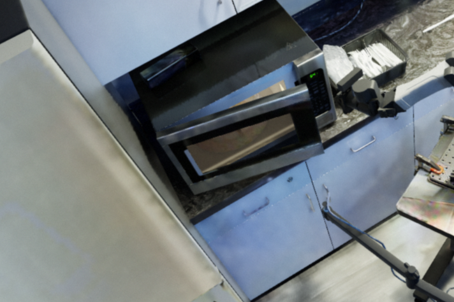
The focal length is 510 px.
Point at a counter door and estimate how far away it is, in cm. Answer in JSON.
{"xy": [252, 264], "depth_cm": 224.5}
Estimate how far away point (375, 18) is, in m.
2.194
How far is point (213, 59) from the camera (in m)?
1.737
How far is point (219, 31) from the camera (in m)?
1.816
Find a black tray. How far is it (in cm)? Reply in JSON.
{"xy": [389, 43], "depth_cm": 199.1}
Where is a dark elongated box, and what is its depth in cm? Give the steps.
Pixel: (159, 74)
Edges: (144, 82), (197, 49)
Apparent size = √((197 - 144)² + (82 - 49)²) = 62 px
Physical size ≈ 21.2 cm
Depth = focal length · physical size / apparent size = 510 · 21.2 / 62 = 174.4 cm
